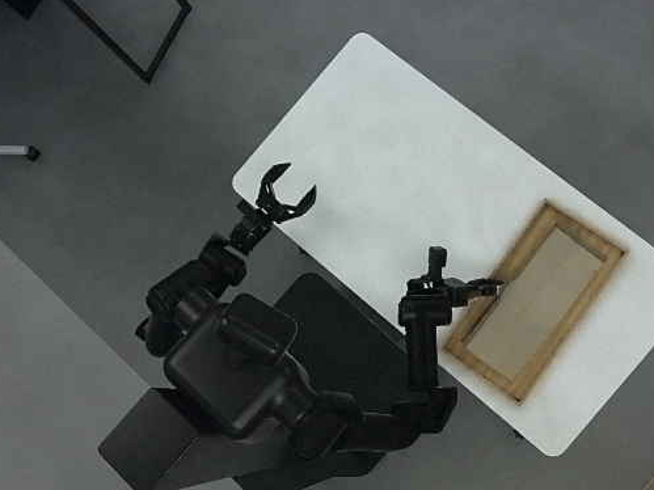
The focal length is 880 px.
- Euclidean distance the tan towel at pixel (523, 295) to the spot at (83, 240): 6 feet
- distance from camera to the wooden tray at pixel (577, 307): 8 feet
- the tan towel at pixel (523, 295) observed depth: 8 feet
- distance camera to the spot at (93, 304): 11 feet
- closer one (the spot at (387, 119), the spot at (190, 425)): the spot at (190, 425)
- depth reading for the spot at (104, 153): 12 feet
